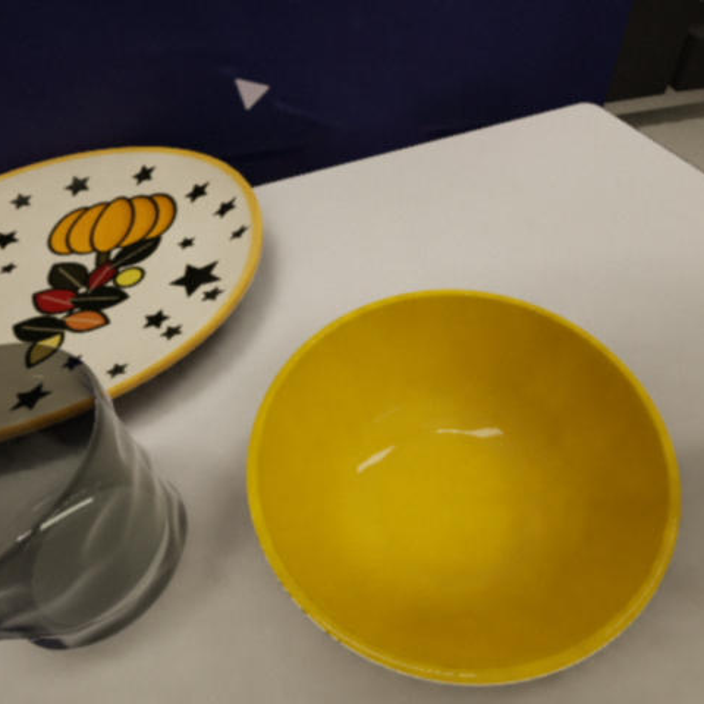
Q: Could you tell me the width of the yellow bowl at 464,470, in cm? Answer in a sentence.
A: From the image, the width of the yellow bowl at 464,470 is estimated at 11.4 centimetres.
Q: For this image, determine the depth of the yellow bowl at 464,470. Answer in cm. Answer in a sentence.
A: The range from the camera to the yellow bowl at 464,470 is 17.9 centimetres.
